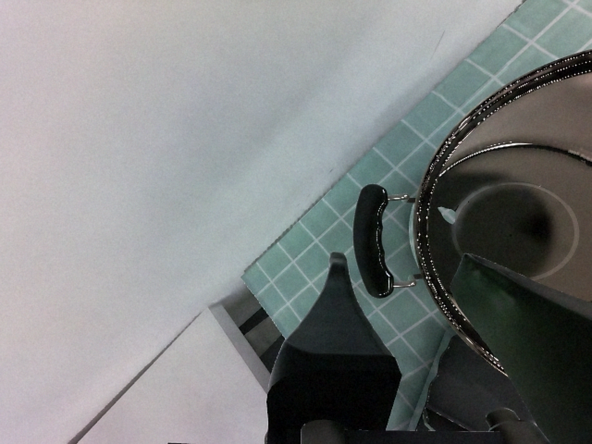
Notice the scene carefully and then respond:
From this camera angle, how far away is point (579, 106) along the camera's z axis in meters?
0.184

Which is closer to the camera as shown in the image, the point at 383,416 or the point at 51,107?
the point at 383,416

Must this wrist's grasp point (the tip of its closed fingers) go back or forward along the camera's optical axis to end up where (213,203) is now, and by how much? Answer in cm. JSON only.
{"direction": "forward", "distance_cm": 5.6}

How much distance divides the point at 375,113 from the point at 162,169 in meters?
0.208

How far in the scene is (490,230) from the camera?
0.257m

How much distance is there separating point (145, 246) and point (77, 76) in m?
0.112

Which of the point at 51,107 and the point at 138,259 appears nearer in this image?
the point at 51,107

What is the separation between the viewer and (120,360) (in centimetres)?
31.4

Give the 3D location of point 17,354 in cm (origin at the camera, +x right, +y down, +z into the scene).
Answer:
(-18.9, 9.0, 15.5)

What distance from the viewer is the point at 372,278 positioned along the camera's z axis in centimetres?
15.6

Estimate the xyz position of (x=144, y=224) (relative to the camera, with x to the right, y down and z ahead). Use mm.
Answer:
(-92, 1, 138)

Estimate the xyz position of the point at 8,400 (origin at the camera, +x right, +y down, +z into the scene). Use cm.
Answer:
(-24.8, 15.4, 19.6)

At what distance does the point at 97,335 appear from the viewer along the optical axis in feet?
0.690

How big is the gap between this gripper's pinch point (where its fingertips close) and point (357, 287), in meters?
0.206

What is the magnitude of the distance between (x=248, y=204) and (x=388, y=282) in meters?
0.131

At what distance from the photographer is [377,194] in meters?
0.157

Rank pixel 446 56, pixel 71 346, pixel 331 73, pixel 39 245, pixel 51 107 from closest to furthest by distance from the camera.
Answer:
pixel 51 107 → pixel 39 245 → pixel 331 73 → pixel 71 346 → pixel 446 56

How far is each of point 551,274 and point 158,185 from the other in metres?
0.367

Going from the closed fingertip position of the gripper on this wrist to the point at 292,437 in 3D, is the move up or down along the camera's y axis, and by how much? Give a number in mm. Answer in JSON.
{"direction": "down", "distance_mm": 22}

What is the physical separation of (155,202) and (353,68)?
15.3 centimetres

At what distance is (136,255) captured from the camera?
157mm

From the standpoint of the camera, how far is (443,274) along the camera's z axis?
0.271 metres

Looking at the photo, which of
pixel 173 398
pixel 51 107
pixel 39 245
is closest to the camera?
pixel 51 107

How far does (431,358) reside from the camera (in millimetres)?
272

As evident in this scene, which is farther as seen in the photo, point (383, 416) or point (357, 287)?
point (357, 287)

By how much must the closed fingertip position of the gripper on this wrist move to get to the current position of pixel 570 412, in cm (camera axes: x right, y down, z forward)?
(2.6, 3.0, -4.9)

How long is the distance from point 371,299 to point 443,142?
0.207 meters
